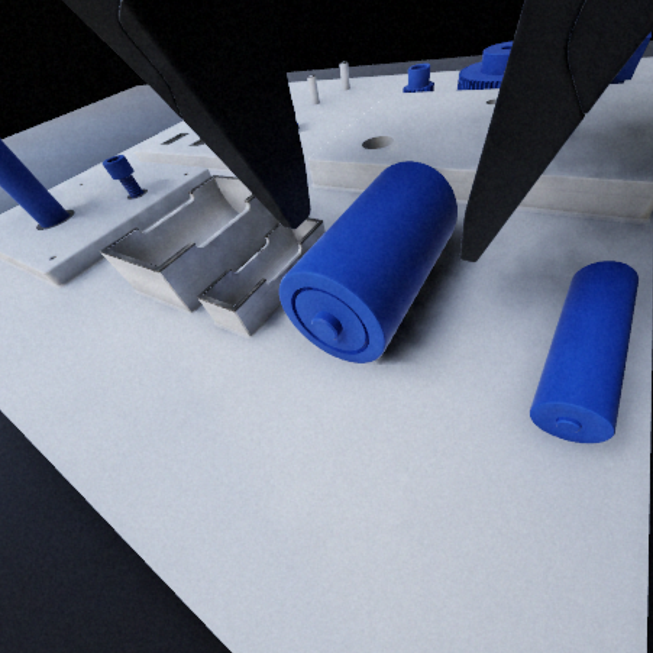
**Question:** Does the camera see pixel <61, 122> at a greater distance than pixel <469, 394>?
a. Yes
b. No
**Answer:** a.

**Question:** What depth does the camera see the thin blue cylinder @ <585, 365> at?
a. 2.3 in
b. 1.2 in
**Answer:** a.

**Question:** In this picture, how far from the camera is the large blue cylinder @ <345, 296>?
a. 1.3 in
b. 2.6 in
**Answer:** b.

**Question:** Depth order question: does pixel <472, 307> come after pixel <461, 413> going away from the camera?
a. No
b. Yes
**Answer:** b.

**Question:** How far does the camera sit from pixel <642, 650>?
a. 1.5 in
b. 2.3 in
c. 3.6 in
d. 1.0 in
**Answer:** a.

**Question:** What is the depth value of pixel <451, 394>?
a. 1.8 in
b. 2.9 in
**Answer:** b.

